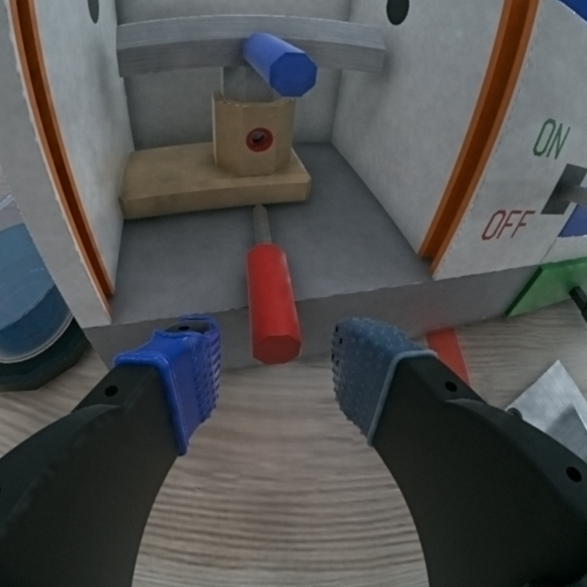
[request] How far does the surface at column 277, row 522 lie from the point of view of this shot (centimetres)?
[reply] 11.6
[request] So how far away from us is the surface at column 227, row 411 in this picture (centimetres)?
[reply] 14.5
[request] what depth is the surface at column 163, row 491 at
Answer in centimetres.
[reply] 11.7
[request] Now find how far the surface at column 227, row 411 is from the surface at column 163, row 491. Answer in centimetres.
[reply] 4.6
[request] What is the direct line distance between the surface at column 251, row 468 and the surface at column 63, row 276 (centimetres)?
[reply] 10.3
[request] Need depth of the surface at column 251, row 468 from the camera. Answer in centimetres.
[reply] 12.9
